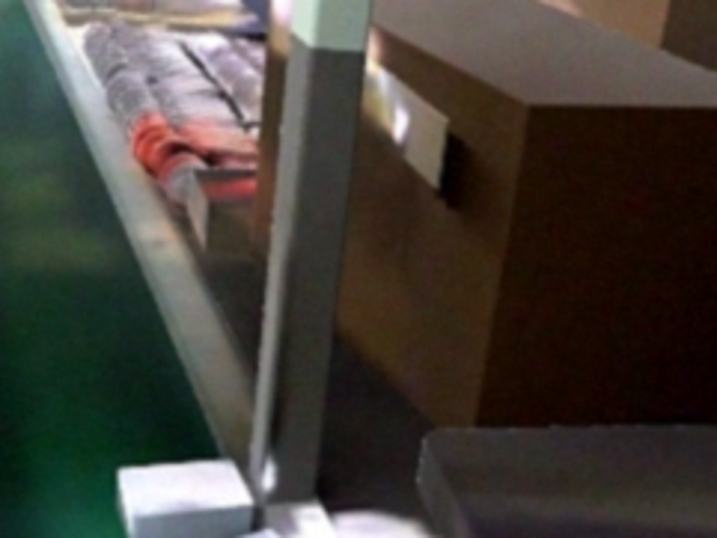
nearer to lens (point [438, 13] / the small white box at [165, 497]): the small white box at [165, 497]
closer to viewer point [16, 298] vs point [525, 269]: point [525, 269]
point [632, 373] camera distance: 4 feet
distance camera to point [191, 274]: 5 feet
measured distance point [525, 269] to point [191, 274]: 2 feet
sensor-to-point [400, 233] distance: 4 feet
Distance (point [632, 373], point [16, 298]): 2 feet
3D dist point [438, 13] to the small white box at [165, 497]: 2 feet
